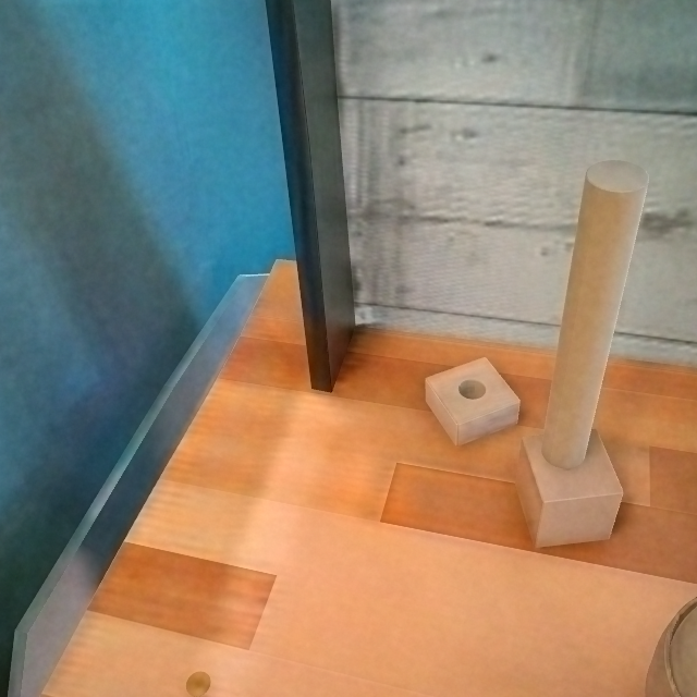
How far is the square block at [476, 395] from me, looking through this camera?
0.32m.
Is point [242, 158] farther from the camera than the pale wooden stick at [604, 205]?
Yes.
How much farther into the scene does point [393, 33] lie than point [573, 370]?
0.04m.
Give the depth of the wooden cube at [567, 512] relative to the camera.
0.26m.
Now determine: point [352, 22] or point [548, 282], which is farther from the camera?
Point [548, 282].
